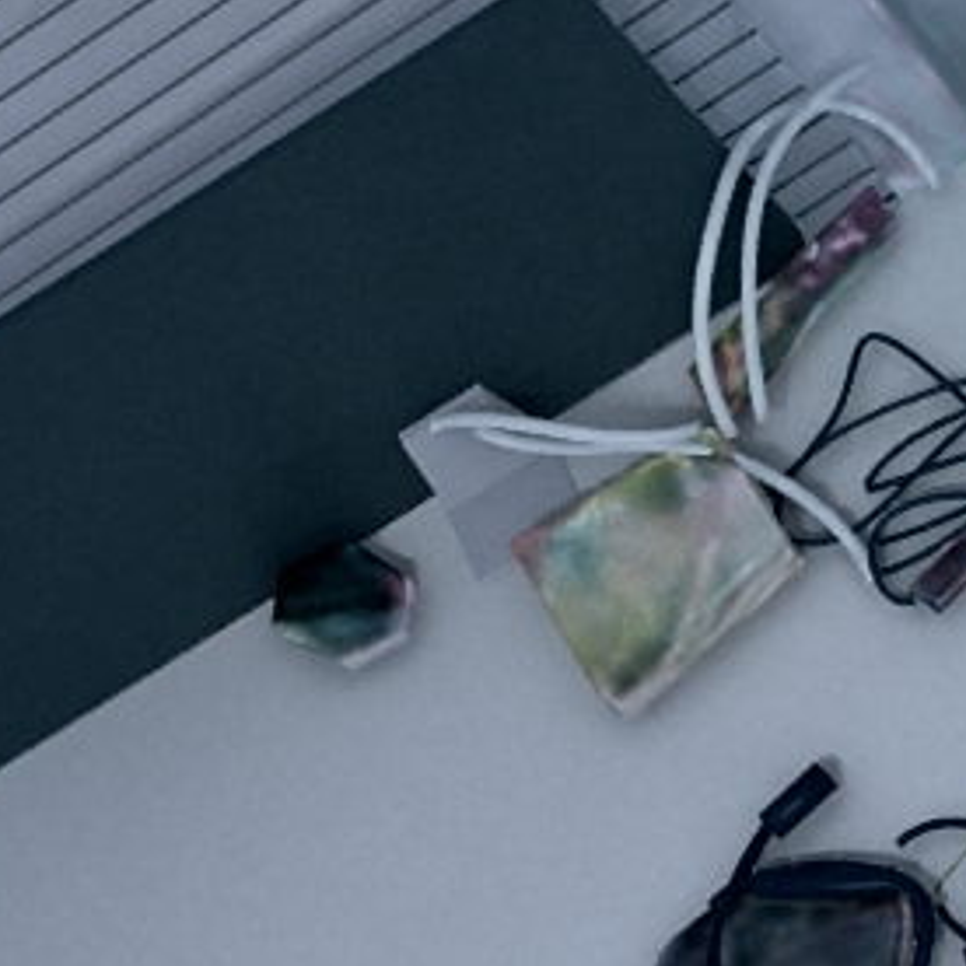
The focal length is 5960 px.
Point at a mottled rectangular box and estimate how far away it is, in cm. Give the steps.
Pixel: (666, 582)
Opposite edges: (563, 633), (772, 505)
Size in the image = sqrt((772 - 563)**2 + (633 - 505)**2) = 245 px
Physical size ~ 10.0 cm
Depth = focal length * physical size / size in the image = 5960 * 10.0 / 245 = 243.3 cm
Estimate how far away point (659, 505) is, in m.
2.429
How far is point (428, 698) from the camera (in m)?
2.470
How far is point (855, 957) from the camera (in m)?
2.306
